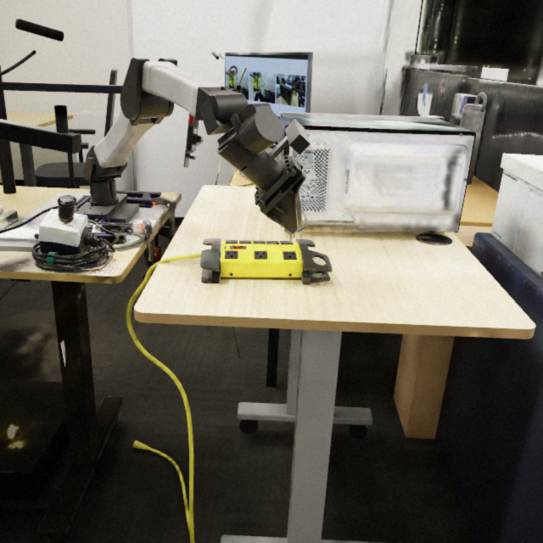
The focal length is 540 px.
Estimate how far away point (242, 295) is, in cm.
97.7
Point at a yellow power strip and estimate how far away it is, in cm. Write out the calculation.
Location: (288, 262)
Endpoints: (200, 261), (330, 262)
Size in pixels = √((330 − 200)² + (262 − 261)²) = 130 px
True size ≈ 25.0 cm
Distance from the camera = focal length × true size ÷ size in pixels = 540 × 25.0 ÷ 130 = 103.8 cm
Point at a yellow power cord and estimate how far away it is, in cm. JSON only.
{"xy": [191, 470], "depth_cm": 121.4}
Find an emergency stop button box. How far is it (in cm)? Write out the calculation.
Location: (66, 239)
Endpoints: (38, 240), (87, 217)
Size in pixels = √((87 − 38)² + (240 − 217)²) = 54 px
True size ≈ 10.5 cm
Distance from the camera = focal length × true size ÷ size in pixels = 540 × 10.5 ÷ 54 = 105.0 cm
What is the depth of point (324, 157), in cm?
123.6
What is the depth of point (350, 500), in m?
1.661
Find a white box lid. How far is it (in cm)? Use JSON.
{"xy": [521, 163], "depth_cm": 143.7}
